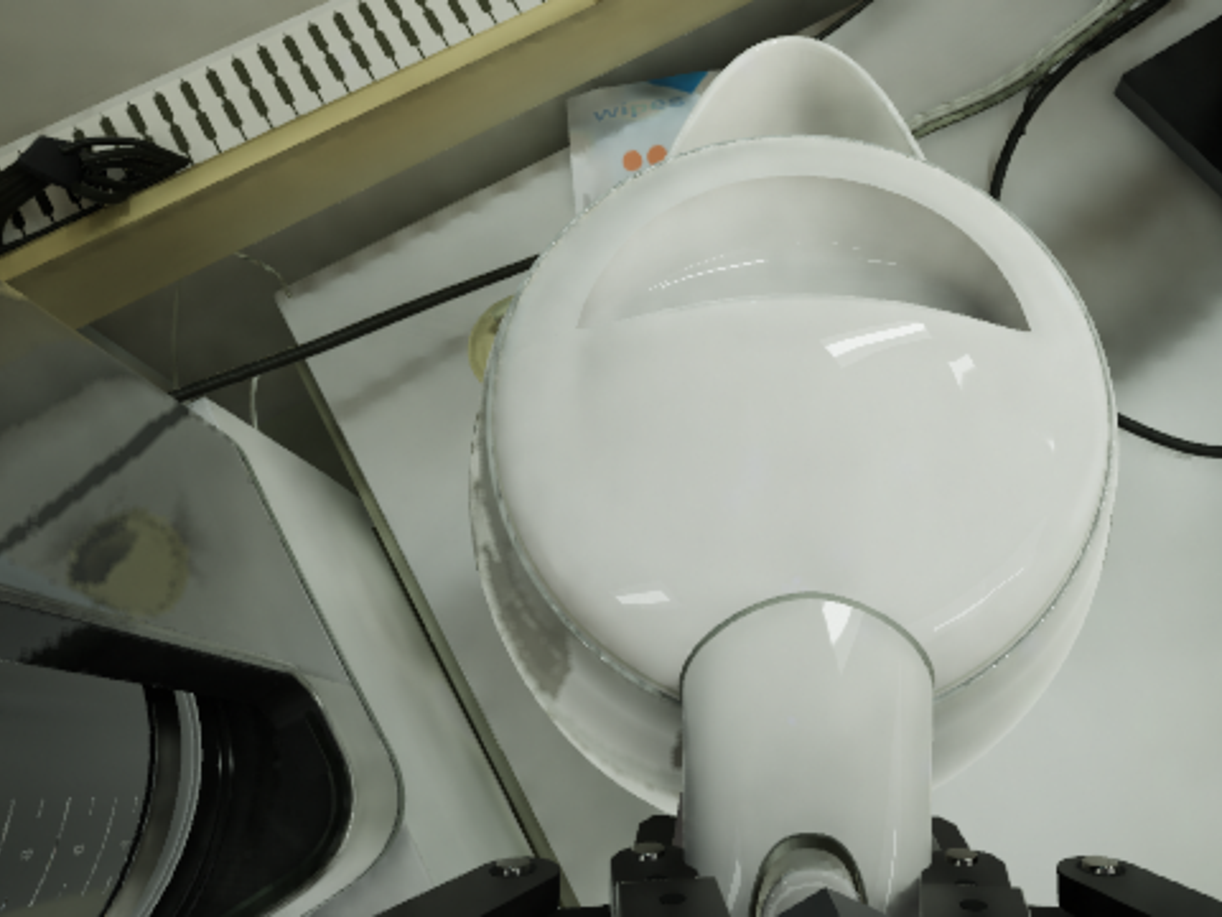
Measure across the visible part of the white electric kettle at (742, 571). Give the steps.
Physical size ≈ 12.1 cm
Edge pixels: (570, 741), (1056, 262)
Size in the image = sqrt((1056 - 570)^2 + (741 - 262)^2) = 682 px
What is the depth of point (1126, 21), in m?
0.594
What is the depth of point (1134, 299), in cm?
56.3
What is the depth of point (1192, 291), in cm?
56.5
